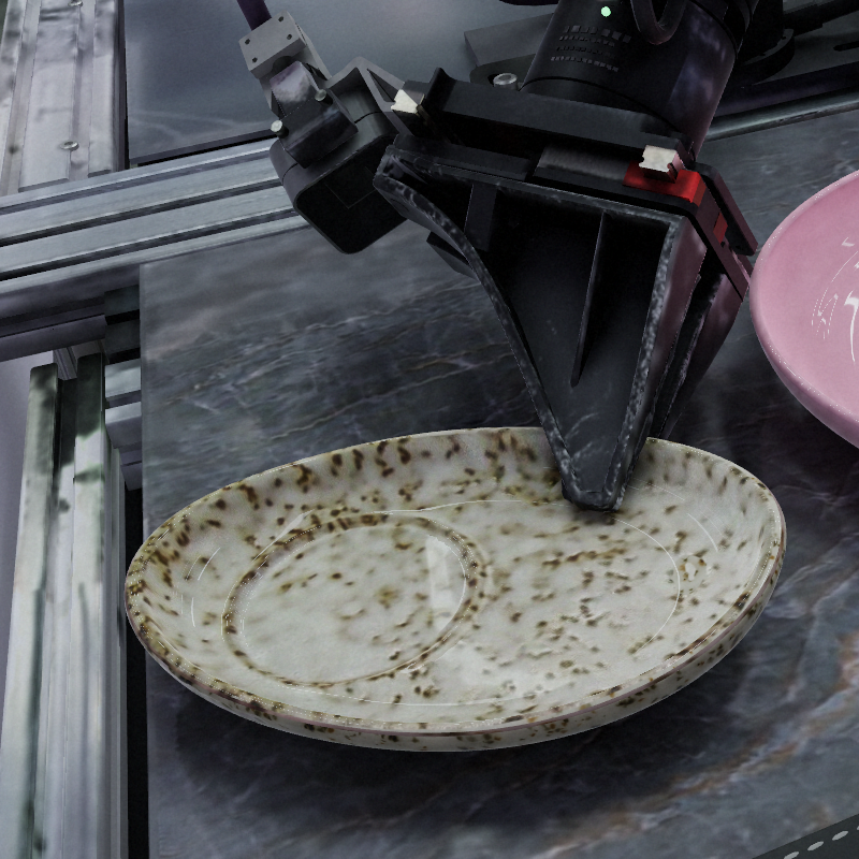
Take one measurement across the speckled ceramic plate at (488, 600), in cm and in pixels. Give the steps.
Physical size ~ 16.9 cm
Edges: (124, 589), (773, 589)
Size in pixels = 773 - 124 = 649 px
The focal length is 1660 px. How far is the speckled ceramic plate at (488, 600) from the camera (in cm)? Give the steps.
Depth = focal length * physical size / size in pixels = 1660 * 16.9 / 649 = 43.2 cm
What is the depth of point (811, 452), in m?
0.488
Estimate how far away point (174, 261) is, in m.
0.640
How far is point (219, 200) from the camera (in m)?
0.677
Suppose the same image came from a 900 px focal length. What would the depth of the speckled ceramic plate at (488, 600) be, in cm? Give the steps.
Depth = focal length * physical size / size in pixels = 900 * 16.9 / 649 = 23.4 cm
